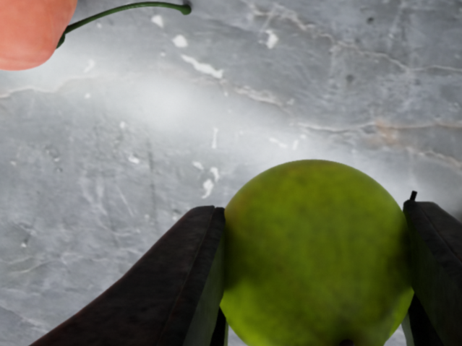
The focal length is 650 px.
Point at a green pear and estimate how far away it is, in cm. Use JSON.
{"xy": [292, 268], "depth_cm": 8.5}
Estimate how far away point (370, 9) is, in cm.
19.3
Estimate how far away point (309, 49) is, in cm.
19.9
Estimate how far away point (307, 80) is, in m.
0.204
